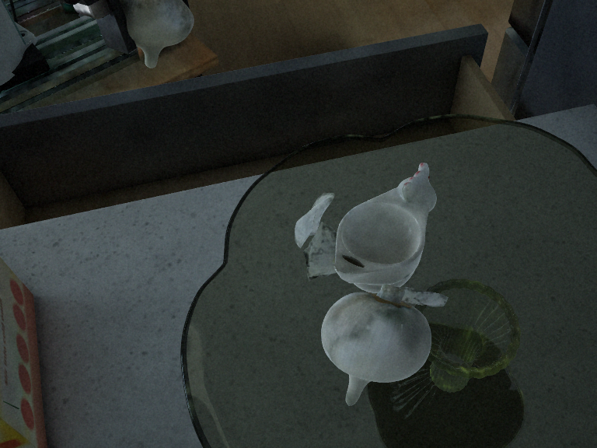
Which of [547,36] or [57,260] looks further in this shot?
[547,36]

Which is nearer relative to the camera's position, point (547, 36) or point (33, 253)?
point (33, 253)

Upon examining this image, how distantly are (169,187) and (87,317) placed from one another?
0.353 meters

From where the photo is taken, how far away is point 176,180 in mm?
807

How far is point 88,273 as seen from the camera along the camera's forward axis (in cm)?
49.6

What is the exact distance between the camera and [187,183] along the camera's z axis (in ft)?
2.637

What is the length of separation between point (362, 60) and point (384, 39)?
1.506 meters

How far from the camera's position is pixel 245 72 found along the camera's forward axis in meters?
0.723

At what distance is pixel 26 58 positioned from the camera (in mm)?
850

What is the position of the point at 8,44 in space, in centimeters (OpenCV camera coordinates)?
(-40.2, -24.9, 82.7)

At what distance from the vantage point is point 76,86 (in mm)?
888

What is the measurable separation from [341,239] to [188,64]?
683mm

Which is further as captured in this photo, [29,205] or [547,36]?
[29,205]

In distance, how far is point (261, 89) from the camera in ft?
2.398

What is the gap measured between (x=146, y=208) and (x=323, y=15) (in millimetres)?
1898

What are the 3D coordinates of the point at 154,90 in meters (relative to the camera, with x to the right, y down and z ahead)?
(-0.172, -0.159, 0.710)

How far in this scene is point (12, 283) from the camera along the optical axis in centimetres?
44.4
